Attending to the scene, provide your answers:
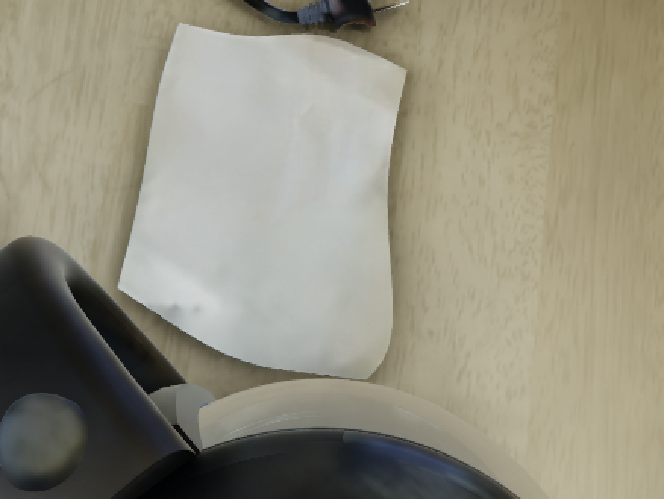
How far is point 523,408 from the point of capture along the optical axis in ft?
1.18

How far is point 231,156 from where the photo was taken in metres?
0.36

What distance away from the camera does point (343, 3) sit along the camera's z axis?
0.39 m

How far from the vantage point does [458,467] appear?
0.16 m

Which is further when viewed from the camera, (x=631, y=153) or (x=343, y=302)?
(x=631, y=153)

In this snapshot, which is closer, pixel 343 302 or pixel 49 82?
pixel 343 302

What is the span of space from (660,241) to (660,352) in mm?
47

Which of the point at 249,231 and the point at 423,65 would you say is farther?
the point at 423,65

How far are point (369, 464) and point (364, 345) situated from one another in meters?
0.21

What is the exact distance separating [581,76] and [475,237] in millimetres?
90

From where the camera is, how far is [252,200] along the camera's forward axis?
1.179 ft

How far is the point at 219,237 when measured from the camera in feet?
1.16

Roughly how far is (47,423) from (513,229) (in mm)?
263

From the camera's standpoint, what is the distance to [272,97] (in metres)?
0.37

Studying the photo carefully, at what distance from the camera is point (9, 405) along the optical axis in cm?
15.8

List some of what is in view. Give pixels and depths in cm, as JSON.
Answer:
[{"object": "white paper towel", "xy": [294, 252], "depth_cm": 36.0}]

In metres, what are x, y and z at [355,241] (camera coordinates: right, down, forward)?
(0.010, -0.003, 0.366)

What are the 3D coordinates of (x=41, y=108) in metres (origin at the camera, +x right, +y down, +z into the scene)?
(-0.130, -0.063, 0.391)
